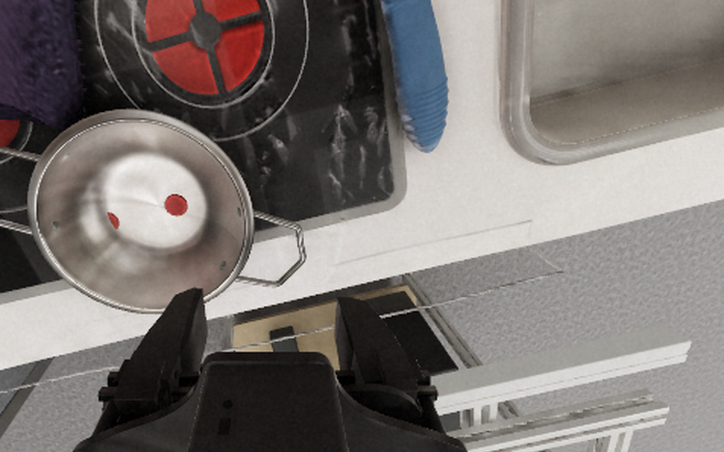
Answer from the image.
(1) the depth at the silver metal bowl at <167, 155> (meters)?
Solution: 0.168 m
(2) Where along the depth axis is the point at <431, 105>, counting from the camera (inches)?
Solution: 7.4 in
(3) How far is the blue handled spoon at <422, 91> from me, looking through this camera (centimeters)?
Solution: 18.4 cm
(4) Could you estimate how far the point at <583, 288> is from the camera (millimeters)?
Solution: 1206 mm
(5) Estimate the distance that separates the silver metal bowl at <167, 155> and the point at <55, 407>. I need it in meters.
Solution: 1.204 m
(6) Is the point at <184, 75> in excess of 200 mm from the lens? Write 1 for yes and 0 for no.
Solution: 0
